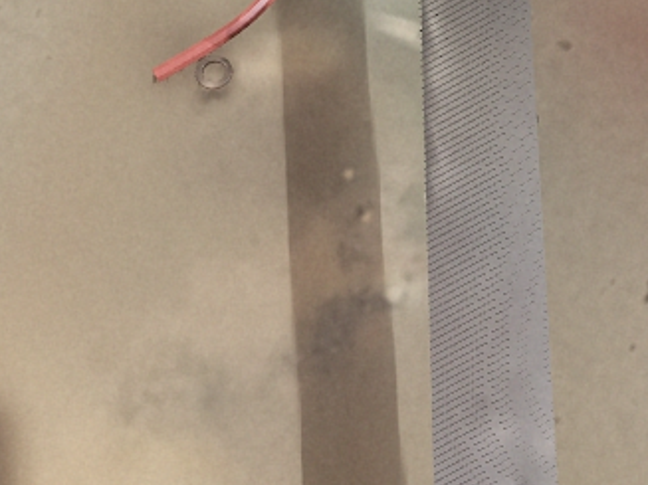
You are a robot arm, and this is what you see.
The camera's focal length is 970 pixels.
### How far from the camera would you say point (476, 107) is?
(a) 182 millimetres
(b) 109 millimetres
a

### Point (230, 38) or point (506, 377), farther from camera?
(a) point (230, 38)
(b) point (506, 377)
a

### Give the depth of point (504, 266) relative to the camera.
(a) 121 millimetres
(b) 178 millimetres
b

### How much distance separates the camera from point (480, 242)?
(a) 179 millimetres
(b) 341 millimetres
a

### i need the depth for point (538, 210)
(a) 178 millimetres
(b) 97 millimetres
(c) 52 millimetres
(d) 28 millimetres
a

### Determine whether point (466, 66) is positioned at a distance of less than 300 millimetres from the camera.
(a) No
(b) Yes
b

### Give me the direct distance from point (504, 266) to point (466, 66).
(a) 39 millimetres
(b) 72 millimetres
a

